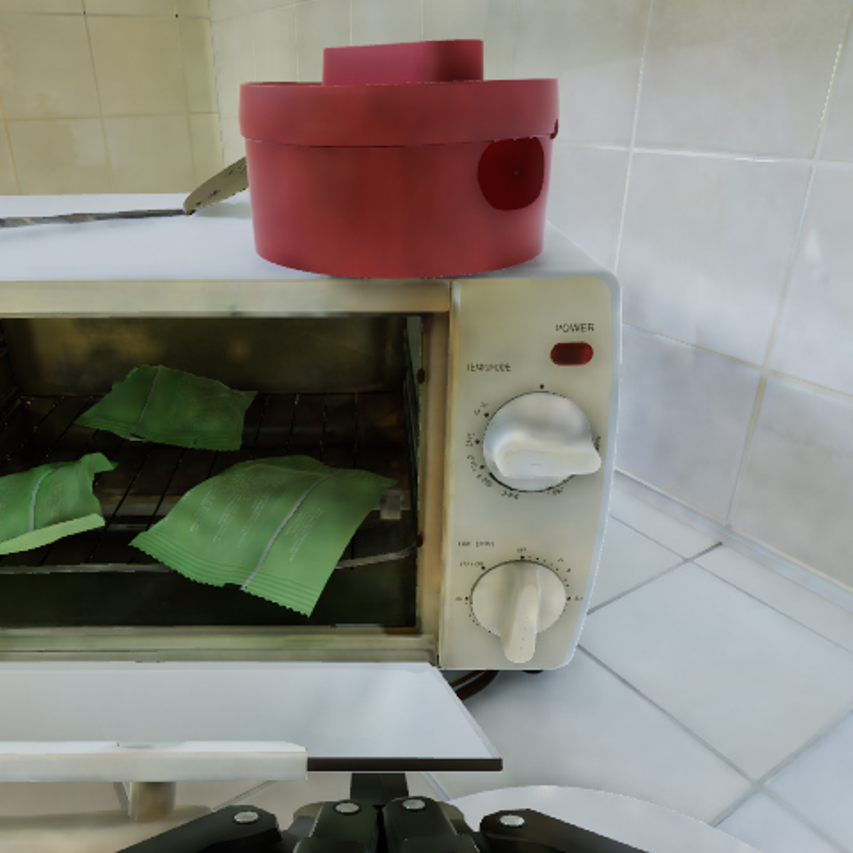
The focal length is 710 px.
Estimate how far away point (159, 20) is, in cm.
88.4
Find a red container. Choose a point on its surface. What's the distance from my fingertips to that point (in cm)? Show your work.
Where the fingertips would meet: at (374, 790), depth ≈ 18.1 cm
Red container: at (338, 176), depth ≈ 23.3 cm
Forward = object depth - fingertip depth = 23.3 - 18.1 = 5.2 cm
Right of the fingertips ≈ -1.1 cm
Down from the fingertips ≈ -17.4 cm
Distance = √(forward² + right² + down²) = √(5.2² + (-1.1)² + (-17.4)²) = 18.2 cm
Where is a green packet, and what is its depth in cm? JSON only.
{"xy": [274, 546], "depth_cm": 30.5}
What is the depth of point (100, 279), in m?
0.253
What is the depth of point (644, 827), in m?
0.253
